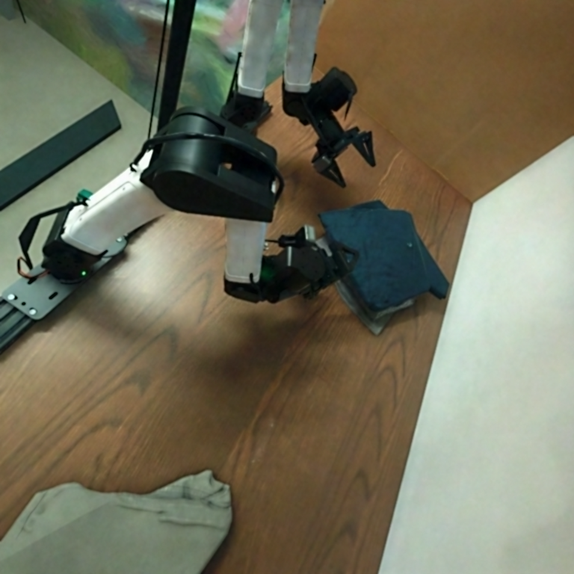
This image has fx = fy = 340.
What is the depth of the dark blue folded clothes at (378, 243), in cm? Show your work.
Physical span ~ 27.8 cm
Endpoints: (357, 204), (409, 299)
Span in pixels = sqrt((409 - 357)**2 + (299 - 204)**2) = 108 px
Depth = focal length * physical span / span in pixels = 340 * 27.8 / 108 = 87.5 cm
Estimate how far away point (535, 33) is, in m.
0.883
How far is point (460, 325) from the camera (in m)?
0.886
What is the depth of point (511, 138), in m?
1.074
